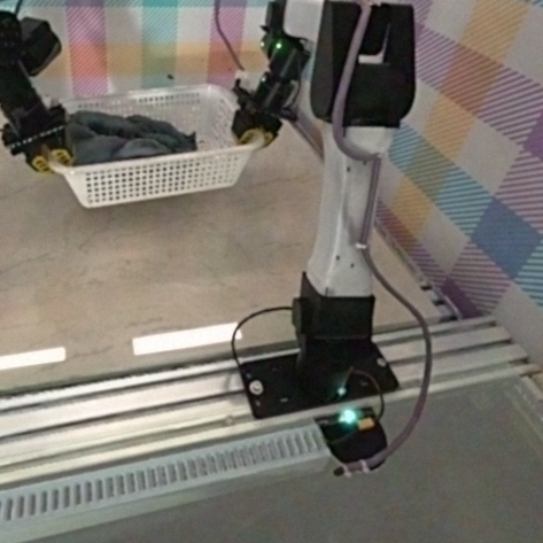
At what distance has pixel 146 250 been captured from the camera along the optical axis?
734mm

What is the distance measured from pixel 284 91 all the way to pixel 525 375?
1.713ft

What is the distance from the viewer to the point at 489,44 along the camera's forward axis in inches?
26.23

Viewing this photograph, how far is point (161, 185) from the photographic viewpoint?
0.70 metres

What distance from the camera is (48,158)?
605 millimetres

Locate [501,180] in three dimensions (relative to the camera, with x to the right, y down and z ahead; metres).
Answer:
(0.329, -0.147, 0.720)

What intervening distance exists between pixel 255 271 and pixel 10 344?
376 mm

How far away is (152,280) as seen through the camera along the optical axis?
698 mm

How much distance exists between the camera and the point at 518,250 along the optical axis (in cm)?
73.0

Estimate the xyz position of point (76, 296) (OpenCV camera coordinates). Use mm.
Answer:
(-295, 35, 649)

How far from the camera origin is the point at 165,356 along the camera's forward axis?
62.5 cm

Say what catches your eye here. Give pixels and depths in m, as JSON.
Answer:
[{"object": "white plastic basket", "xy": [77, 175], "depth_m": 0.612}]

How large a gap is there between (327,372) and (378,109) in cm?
31.1

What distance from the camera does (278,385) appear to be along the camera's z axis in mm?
630
